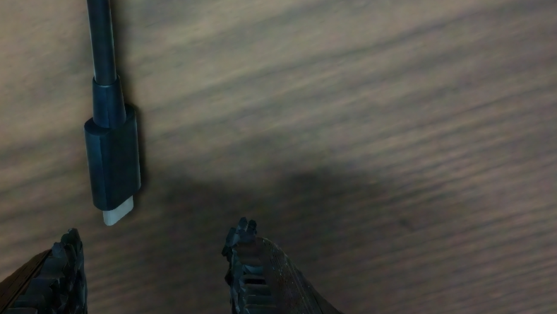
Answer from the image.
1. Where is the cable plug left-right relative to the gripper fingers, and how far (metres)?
0.012 m to the left
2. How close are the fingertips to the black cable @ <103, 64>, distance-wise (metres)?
0.040 m
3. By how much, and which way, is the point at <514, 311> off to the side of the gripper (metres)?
0.093 m to the right
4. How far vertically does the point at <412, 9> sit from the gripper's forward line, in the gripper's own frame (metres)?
0.033 m up
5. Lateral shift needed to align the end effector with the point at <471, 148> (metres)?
0.068 m to the right
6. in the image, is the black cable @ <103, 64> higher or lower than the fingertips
higher
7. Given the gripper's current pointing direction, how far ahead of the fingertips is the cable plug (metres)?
0.032 m
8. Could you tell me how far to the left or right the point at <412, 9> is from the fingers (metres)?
0.049 m to the right
